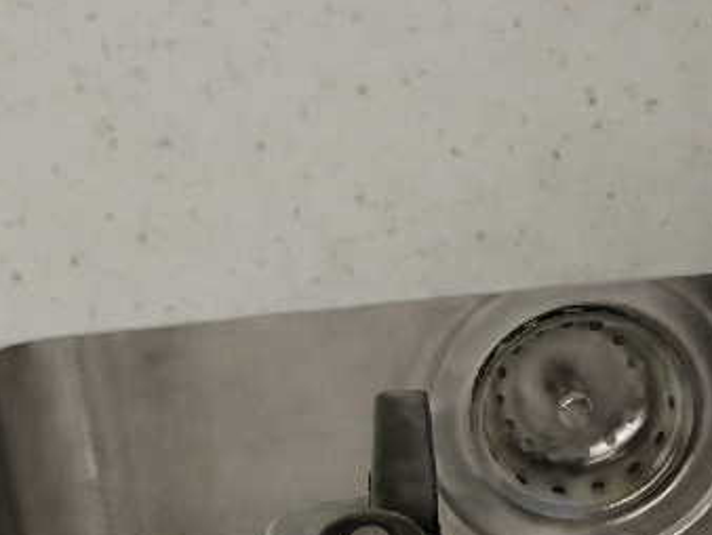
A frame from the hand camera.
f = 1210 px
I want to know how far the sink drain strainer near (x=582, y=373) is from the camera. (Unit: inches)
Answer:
roughly 18.2 in
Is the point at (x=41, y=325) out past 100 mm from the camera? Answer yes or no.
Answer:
yes
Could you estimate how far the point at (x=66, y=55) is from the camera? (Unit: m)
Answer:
roughly 0.237 m
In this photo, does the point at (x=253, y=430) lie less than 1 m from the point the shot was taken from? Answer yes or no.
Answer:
yes
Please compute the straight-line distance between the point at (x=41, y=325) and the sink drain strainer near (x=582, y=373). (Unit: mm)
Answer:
roughly 259 mm
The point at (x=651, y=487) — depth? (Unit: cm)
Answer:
roughly 44.6 cm
